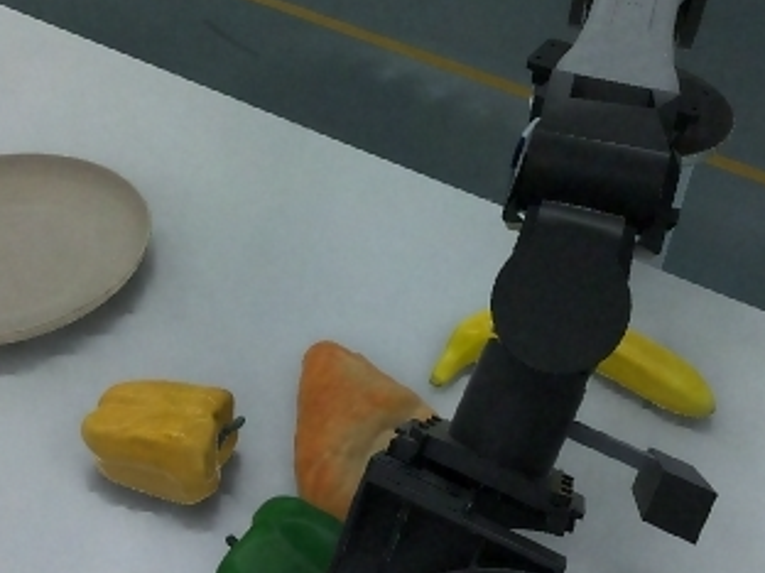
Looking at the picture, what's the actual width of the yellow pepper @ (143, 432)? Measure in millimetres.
85
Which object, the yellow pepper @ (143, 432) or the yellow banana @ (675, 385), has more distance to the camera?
yellow banana
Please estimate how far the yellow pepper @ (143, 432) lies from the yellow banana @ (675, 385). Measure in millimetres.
347
